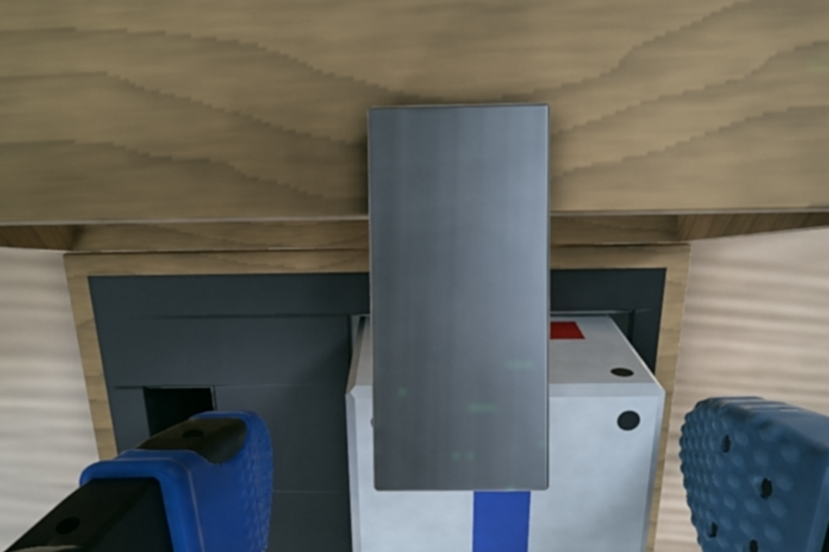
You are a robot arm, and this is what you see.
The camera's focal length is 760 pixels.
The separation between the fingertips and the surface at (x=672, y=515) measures 3.4 inches.
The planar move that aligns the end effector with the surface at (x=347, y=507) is 0.9 inches to the left and 1.1 inches down.
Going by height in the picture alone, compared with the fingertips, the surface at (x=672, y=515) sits lower.
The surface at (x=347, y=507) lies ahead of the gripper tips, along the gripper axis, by 0.7 inches.
